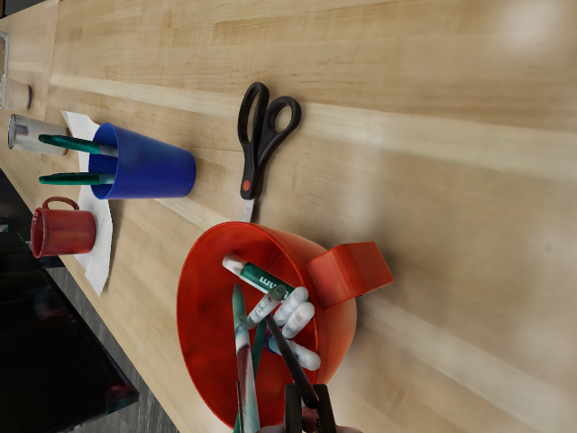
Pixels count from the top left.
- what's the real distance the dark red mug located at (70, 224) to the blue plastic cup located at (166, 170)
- 322 millimetres
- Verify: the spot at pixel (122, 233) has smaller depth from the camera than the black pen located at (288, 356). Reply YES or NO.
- NO
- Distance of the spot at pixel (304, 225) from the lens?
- 273 millimetres
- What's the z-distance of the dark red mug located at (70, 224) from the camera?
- 541 millimetres
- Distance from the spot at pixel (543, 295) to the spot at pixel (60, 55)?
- 1025 millimetres
